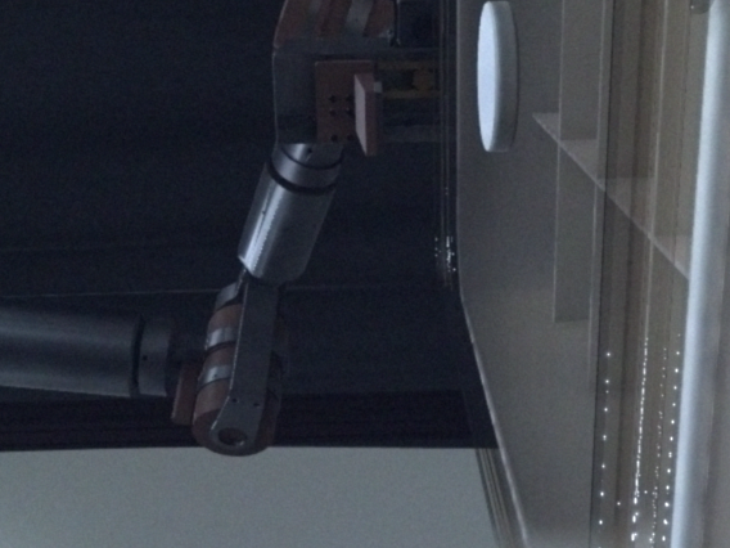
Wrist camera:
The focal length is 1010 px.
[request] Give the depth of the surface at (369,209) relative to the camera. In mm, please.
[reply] ~1783 mm
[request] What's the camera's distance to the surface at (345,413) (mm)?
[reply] ~1676 mm
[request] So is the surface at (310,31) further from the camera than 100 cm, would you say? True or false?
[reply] false
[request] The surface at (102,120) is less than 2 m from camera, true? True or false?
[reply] true
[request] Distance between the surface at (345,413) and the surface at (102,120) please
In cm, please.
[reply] ~63 cm
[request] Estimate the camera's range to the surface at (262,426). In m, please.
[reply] ~0.80 m
